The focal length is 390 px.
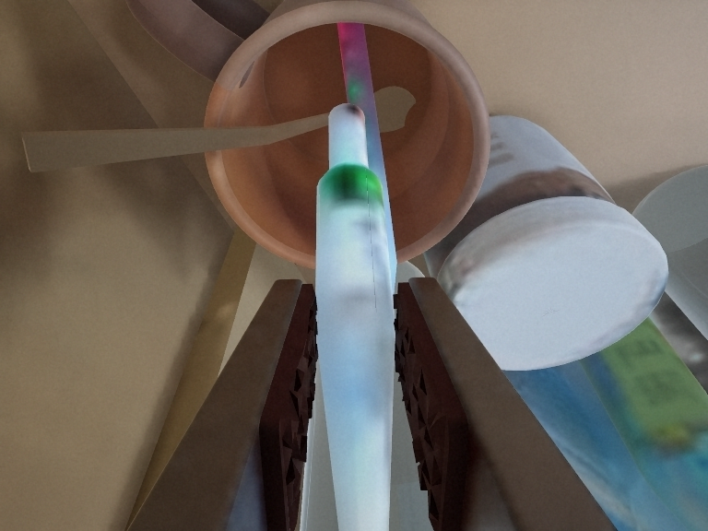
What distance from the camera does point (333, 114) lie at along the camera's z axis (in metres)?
0.103

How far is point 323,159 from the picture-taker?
210mm

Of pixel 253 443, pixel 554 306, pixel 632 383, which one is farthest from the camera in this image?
pixel 632 383

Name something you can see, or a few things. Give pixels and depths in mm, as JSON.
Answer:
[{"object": "spoon", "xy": [162, 142], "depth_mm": 103}, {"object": "white pen", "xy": [353, 192], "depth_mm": 84}]

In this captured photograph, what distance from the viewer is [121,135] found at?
0.094 metres

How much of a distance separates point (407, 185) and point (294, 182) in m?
0.053

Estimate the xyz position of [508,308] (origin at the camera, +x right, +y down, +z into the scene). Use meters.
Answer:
(0.060, 0.017, 0.150)

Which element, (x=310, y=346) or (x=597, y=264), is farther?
(x=597, y=264)

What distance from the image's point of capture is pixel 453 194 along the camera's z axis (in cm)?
14.1

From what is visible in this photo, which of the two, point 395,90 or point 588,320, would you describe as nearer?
point 588,320

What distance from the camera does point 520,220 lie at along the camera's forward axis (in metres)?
0.133

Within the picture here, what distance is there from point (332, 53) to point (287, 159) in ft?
0.172

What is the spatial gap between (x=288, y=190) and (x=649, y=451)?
22.2 centimetres

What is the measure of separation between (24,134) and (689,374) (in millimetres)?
298

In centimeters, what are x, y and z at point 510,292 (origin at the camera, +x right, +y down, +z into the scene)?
(5.8, 1.0, 14.5)

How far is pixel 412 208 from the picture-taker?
6.41 inches

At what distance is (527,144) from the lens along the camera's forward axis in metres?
0.168

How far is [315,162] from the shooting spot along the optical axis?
0.207 meters
